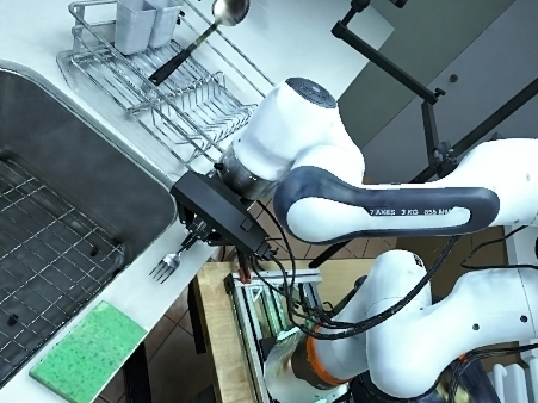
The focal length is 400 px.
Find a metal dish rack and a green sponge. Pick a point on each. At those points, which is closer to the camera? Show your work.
Metal dish rack: at (80, 20), depth ≈ 67.4 cm
Green sponge: at (106, 348), depth ≈ 52.0 cm
Comparison: 52.0 < 67.4
Closer: green sponge
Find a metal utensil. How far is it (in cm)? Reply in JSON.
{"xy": [171, 260], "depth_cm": 64.7}
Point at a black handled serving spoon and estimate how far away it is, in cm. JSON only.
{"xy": [232, 5], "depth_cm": 94.9}
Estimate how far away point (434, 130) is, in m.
1.015
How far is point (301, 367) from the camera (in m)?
0.759
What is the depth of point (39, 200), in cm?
83.2
